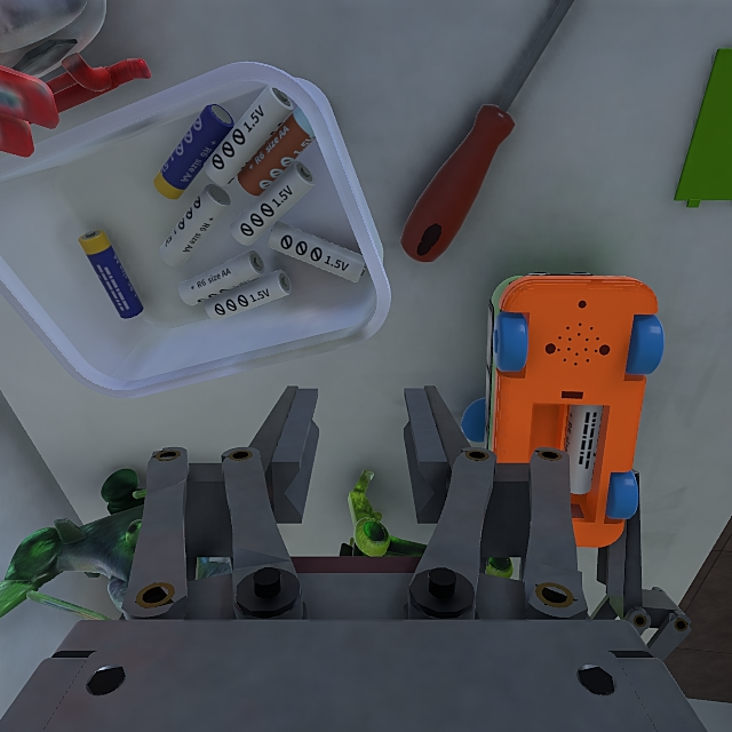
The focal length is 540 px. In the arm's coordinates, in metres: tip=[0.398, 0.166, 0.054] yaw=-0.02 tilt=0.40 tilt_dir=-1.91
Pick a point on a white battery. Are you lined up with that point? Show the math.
White battery: at (270, 102)
Going straight down, the gripper lands at: (389, 276)
Gap right in the picture ≈ -0.050 m
Gap up in the picture ≈ 0.088 m
Picture right, in the arm's axes = (cos(yaw), sin(yaw)) = (cos(-0.02), sin(-0.02)) = (1.000, -0.020)
Picture up, in the arm's axes = (-sin(yaw), cos(yaw)) = (0.020, 1.000)
Move = gap right × picture right + gap up × picture up = -0.050 × (1.000, -0.020) + 0.088 × (0.020, 1.000) = (-0.048, 0.089) m
Target = tip + move = (0.398, 0.166) + (-0.048, 0.089) = (0.350, 0.255) m
Distance to move = √((-0.048)² + 0.089²) = 0.101 m
Lined up (within 0.02 m)? 0.101 ≥ 0.02, so no
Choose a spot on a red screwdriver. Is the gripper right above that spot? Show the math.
Red screwdriver: at (466, 164)
Going straight down, the gripper lands at: (389, 276)
Gap right in the picture ≈ 0.034 m
Gap up in the picture ≈ 0.067 m
Picture right, in the arm's axes = (cos(yaw), sin(yaw)) = (cos(-0.02), sin(-0.02)) = (1.000, -0.020)
Picture up, in the arm's axes = (-sin(yaw), cos(yaw)) = (0.020, 1.000)
Move = gap right × picture right + gap up × picture up = 0.034 × (1.000, -0.020) + 0.067 × (0.020, 1.000) = (0.035, 0.066) m
Target = tip + move = (0.398, 0.166) + (0.035, 0.066) = (0.433, 0.232) m
Distance to move = √(0.035² + 0.066²) = 0.075 m
Lined up (within 0.02 m)? 0.075 ≥ 0.02, so no
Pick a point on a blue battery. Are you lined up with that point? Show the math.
Blue battery: at (196, 153)
Going straight down, the gripper lands at: (389, 276)
Gap right in the picture ≈ -0.087 m
Gap up in the picture ≈ 0.065 m
Picture right, in the arm's axes = (cos(yaw), sin(yaw)) = (cos(-0.02), sin(-0.02)) = (1.000, -0.020)
Picture up, in the arm's axes = (-sin(yaw), cos(yaw)) = (0.020, 1.000)
Move = gap right × picture right + gap up × picture up = -0.087 × (1.000, -0.020) + 0.065 × (0.020, 1.000) = (-0.086, 0.067) m
Target = tip + move = (0.398, 0.166) + (-0.086, 0.067) = (0.312, 0.233) m
Distance to move = √((-0.086)² + 0.067²) = 0.109 m
Lined up (within 0.02 m)? 0.109 ≥ 0.02, so no
